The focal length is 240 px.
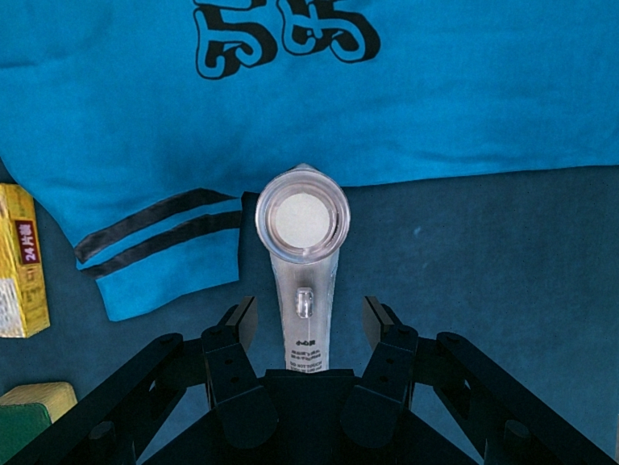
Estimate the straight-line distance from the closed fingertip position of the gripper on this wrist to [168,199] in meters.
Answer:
0.173

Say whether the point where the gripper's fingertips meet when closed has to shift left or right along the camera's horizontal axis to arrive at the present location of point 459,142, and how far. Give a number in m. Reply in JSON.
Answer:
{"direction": "right", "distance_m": 0.143}

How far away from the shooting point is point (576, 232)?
0.241m

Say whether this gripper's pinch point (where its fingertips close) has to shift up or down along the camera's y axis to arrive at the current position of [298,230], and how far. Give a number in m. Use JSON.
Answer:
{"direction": "up", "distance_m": 0.051}

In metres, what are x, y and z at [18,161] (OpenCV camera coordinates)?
(-0.264, -0.064, 0.214)

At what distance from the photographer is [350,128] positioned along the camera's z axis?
0.727 ft

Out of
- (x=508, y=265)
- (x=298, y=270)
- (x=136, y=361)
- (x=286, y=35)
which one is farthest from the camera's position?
(x=508, y=265)

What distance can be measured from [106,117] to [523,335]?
478 mm

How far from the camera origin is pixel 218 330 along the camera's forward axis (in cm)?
10.3

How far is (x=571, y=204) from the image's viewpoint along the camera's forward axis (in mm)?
237

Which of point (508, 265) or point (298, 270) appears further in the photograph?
point (508, 265)

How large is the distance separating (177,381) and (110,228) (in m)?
0.195

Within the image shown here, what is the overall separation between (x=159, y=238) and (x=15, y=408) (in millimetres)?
218

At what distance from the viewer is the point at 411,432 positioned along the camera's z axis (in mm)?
61

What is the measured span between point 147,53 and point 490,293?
0.407m

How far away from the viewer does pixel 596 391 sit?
26.7 centimetres

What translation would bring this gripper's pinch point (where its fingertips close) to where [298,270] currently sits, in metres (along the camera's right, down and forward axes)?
(-0.007, -0.025, 0.004)

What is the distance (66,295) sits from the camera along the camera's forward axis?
0.812 ft

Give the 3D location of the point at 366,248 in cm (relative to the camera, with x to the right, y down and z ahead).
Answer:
(5.8, 1.6, 24.2)

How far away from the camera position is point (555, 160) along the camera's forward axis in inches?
8.98

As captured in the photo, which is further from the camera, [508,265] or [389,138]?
[508,265]

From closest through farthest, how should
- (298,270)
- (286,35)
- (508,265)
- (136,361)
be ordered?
1. (136,361)
2. (298,270)
3. (286,35)
4. (508,265)

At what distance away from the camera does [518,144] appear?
226mm

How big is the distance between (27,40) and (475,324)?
0.502 metres

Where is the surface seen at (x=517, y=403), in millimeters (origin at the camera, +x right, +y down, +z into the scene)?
(60, 49, 68)

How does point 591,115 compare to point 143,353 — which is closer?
point 143,353

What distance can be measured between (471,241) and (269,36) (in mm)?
275
